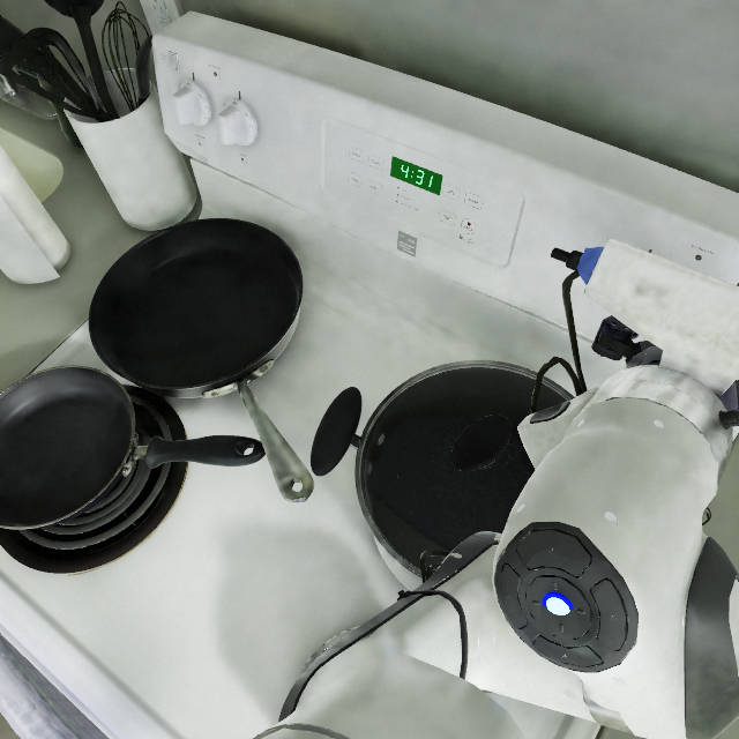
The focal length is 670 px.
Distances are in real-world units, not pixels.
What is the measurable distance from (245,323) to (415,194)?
298 millimetres

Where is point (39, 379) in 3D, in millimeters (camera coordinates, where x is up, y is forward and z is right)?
(-12, 816, -401)

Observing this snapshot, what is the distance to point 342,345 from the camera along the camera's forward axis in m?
0.85

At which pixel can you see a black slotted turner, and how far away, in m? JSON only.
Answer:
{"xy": [56, 40], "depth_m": 0.746}

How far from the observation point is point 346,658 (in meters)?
0.28

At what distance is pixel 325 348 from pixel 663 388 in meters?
0.52

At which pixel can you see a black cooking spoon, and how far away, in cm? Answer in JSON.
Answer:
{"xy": [82, 21], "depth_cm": 84.9}

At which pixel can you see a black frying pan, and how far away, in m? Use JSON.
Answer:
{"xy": [193, 289], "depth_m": 0.906}

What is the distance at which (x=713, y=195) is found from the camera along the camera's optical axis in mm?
558

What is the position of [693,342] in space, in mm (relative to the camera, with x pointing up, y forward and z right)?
(16, 391, 189)

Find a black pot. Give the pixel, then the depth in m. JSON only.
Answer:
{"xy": [323, 460], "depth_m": 0.640}

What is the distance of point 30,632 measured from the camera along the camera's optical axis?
0.69m

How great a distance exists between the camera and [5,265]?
2.998ft

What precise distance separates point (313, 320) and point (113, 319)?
26.0cm

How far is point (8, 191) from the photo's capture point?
84.9cm

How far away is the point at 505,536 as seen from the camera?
1.065 feet

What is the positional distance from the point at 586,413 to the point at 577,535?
113 millimetres

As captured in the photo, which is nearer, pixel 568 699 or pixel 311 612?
pixel 568 699

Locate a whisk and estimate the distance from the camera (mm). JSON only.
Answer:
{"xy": [117, 19], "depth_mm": 803}

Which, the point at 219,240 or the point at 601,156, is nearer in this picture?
the point at 601,156

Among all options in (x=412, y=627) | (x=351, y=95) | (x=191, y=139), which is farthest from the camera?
(x=191, y=139)

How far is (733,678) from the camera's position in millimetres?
328
